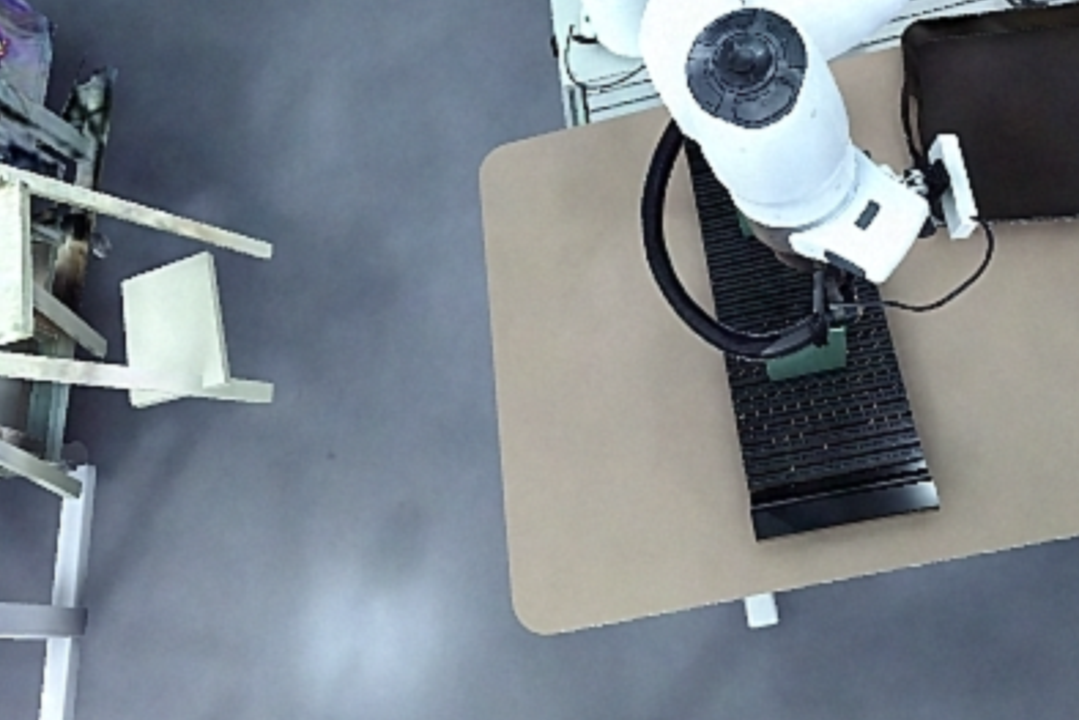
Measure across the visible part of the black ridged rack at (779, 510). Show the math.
True span ≈ 17.6 cm
Edge pixels: (739, 438), (910, 407)
Span in pixels = sqrt((910 - 739)^2 + (438 - 407)^2) = 174 px
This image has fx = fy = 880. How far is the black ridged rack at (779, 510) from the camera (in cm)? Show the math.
Distance from the camera = focal length * true span / span in pixels = 880 * 17.6 / 174 = 89.0 cm
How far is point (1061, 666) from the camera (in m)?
1.570
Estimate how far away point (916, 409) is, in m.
0.920
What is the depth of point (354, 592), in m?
1.875
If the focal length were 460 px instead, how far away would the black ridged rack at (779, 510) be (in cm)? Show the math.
Distance from the camera = focal length * true span / span in pixels = 460 * 17.6 / 174 = 46.5 cm
